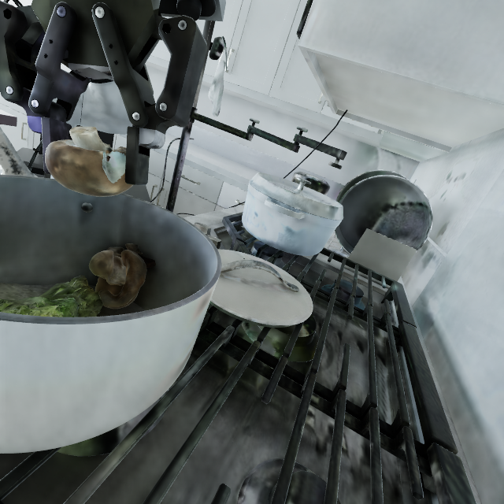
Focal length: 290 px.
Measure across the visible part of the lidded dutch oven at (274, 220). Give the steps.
Physical size: about 20.8 cm
Endpoints: (244, 208), (327, 241)
Size in pixels = sqrt((327 - 244)^2 + (241 - 208)^2) = 89 px
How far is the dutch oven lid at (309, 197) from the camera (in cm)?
65.2
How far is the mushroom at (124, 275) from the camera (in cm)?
30.0
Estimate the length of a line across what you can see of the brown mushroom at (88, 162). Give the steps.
Physical size: about 4.7 cm
Endpoints: (88, 126), (88, 195)
Size in pixels = 195 - 126 = 69 px
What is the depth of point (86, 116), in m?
0.709
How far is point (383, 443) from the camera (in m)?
0.296
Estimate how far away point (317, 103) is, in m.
1.882
